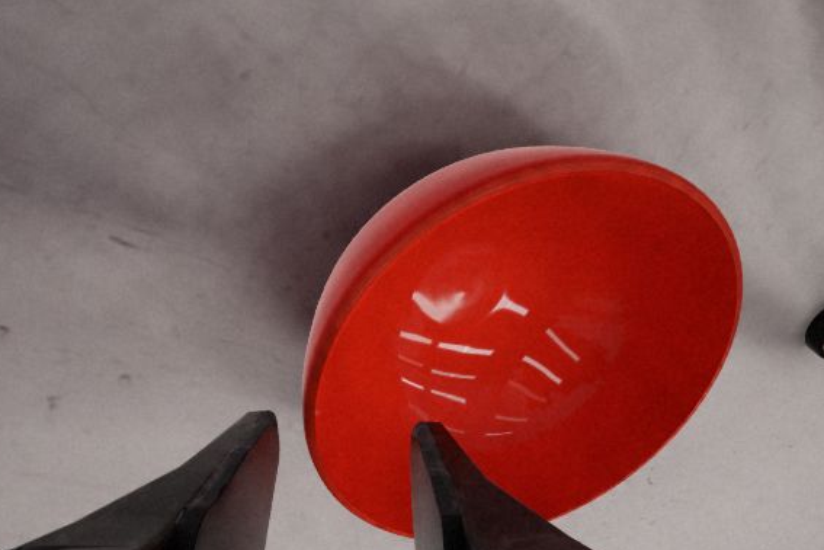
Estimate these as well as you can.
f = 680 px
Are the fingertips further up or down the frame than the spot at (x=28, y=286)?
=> The fingertips are further down in the frame.
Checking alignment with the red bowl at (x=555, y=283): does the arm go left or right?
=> Right.
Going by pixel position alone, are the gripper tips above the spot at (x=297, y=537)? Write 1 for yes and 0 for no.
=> 1.
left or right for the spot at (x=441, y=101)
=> I'd say right.
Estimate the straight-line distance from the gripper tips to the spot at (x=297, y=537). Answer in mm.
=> Roughly 140 mm.
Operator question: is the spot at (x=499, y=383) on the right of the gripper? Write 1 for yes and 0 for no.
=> 1
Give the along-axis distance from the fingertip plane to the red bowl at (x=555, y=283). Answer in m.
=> Approximately 0.069 m.
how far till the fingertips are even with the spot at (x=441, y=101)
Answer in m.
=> Still 0.086 m.
